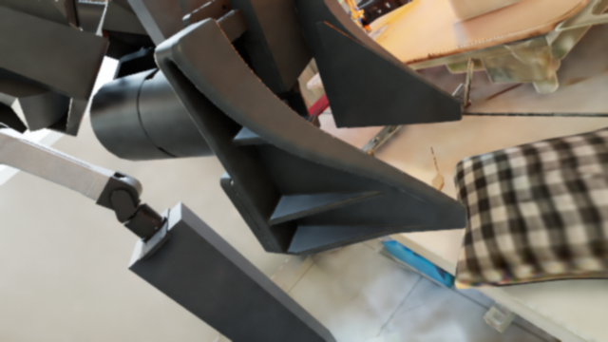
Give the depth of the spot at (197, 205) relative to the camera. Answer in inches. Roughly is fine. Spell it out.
Forty-six inches.
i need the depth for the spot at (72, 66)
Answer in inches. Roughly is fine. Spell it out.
Six inches.
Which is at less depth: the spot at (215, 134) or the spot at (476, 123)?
The spot at (215, 134).
